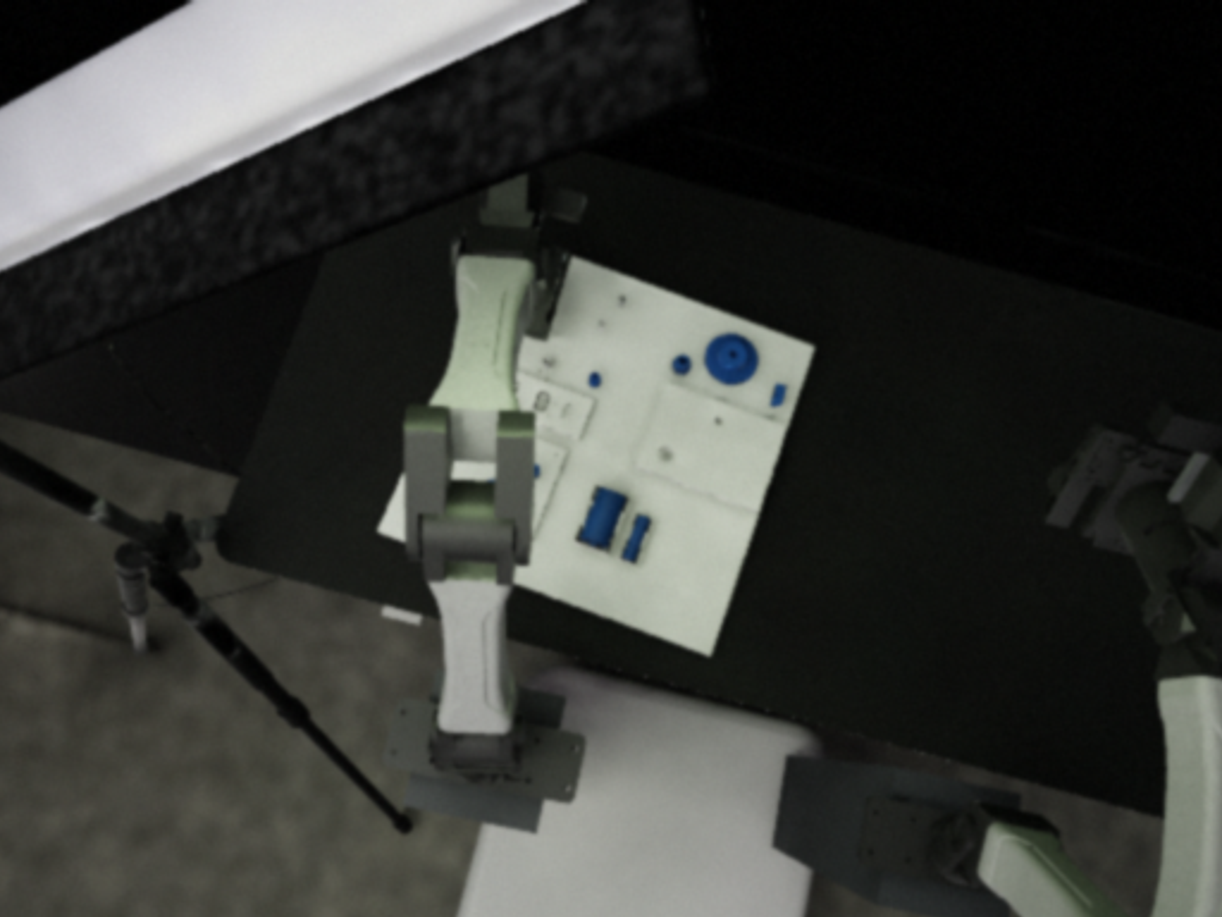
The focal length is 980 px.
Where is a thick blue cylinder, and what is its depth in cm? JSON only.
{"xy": [607, 509], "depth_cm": 105.3}
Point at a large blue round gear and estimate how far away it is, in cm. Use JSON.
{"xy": [724, 359], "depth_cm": 112.0}
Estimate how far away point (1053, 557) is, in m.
1.123
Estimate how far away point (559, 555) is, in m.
1.069
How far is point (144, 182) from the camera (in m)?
0.375
